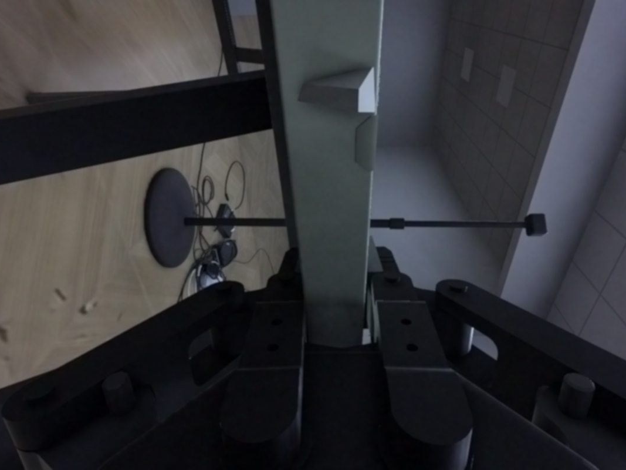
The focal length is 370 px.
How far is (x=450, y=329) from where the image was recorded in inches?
4.06

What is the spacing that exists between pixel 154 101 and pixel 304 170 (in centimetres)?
12.1

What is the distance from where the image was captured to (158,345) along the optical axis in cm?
8.5

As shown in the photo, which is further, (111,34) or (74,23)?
(111,34)

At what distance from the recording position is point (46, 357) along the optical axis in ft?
3.094

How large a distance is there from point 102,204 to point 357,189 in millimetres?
1282

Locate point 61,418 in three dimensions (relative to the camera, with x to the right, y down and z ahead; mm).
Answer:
(-47, 34, 70)

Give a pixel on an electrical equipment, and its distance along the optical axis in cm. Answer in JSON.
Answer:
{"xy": [206, 282], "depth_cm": 191.6}

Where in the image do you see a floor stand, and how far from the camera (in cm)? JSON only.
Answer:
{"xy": [165, 227], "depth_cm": 148.6}

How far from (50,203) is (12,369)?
400 mm

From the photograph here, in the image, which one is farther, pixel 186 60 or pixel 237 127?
pixel 186 60

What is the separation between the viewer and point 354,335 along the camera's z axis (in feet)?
0.318

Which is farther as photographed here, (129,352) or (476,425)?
(129,352)

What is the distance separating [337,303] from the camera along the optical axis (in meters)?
0.088

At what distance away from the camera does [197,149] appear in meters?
1.890

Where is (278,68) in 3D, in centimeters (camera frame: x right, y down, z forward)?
(-0.5, -2.4, 5.2)

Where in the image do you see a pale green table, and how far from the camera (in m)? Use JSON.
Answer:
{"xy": [333, 46], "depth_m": 0.050}

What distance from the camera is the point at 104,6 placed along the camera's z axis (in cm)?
116.6

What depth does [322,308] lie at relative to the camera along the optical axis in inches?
3.53

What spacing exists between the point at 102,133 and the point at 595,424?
0.603 ft
